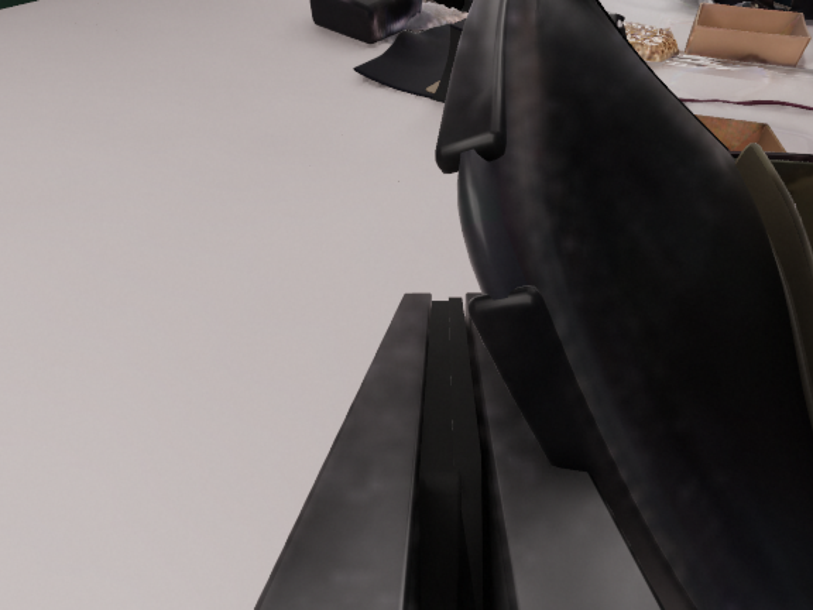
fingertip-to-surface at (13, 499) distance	28.9 cm.
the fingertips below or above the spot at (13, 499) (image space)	Above.
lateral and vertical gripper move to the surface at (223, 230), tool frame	Left by 18.4 cm, then down by 3.9 cm.
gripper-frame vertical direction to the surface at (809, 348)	Down.
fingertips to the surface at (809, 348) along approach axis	4.9 cm.
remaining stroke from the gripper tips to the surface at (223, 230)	34.3 cm.
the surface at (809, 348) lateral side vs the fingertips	Right.
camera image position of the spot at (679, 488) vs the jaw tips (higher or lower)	Lower.
